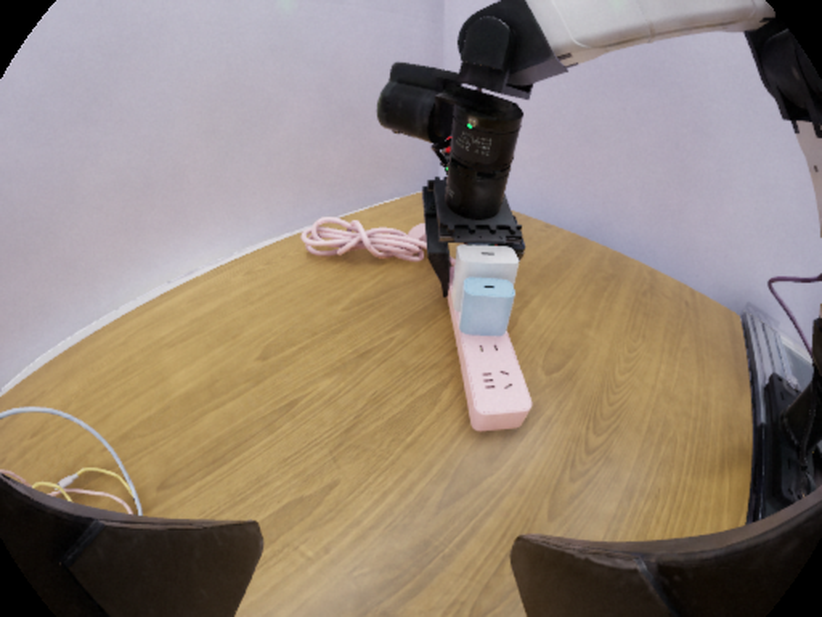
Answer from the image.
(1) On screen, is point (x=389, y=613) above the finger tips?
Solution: no
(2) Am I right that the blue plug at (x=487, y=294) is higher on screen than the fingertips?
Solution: yes
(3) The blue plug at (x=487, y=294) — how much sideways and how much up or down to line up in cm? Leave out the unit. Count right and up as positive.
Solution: 6.7, 4.2
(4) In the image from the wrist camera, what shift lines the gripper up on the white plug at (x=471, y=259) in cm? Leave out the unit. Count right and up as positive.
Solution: 5.8, 7.0
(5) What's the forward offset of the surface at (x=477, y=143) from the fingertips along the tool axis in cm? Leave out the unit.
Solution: 18.2
